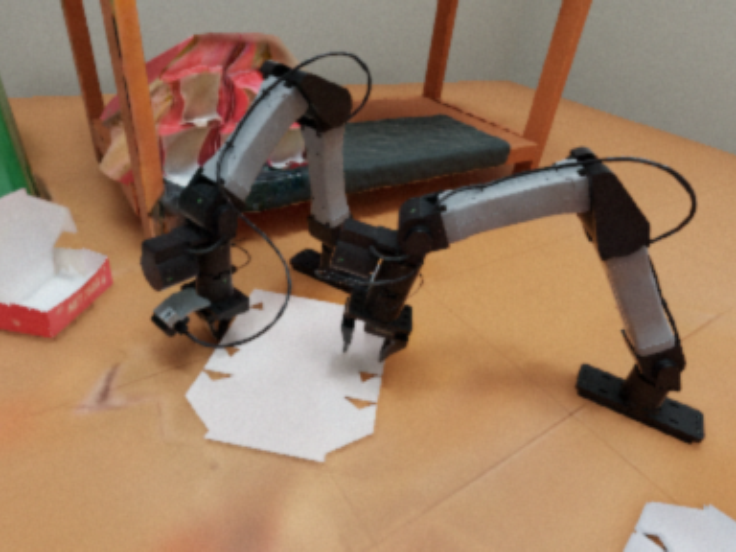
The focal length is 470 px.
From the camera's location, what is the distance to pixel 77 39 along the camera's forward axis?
45.81 inches

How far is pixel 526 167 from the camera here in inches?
63.88

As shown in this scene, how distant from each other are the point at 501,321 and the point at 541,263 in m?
0.294

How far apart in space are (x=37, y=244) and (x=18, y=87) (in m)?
1.302

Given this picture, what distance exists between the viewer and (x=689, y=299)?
3.618ft

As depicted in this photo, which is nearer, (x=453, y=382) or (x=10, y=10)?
(x=453, y=382)

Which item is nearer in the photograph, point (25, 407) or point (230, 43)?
point (25, 407)

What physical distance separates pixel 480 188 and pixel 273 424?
17.58 inches

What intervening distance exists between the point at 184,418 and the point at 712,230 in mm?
1594

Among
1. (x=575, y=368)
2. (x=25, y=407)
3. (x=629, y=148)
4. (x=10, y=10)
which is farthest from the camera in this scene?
(x=629, y=148)

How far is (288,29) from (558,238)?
1662 millimetres

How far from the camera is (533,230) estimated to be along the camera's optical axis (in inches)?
51.79

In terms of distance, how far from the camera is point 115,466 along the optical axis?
2.027 feet

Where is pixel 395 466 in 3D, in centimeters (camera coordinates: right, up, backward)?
(4.0, -27.0, -65.9)

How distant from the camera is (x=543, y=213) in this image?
0.588m

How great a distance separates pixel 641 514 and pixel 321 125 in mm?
729

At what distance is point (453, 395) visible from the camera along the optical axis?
2.553 ft

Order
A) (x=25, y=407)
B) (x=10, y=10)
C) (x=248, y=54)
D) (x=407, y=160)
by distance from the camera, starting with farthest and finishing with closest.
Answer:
(x=10, y=10)
(x=407, y=160)
(x=248, y=54)
(x=25, y=407)

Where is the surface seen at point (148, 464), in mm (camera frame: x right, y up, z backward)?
(-291, -251, -624)

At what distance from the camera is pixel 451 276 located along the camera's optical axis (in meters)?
1.075

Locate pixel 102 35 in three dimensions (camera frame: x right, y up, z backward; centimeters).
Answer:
(-102.5, 93.0, -181.9)

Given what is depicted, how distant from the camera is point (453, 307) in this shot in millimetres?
979

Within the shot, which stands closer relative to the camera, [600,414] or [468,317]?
[600,414]
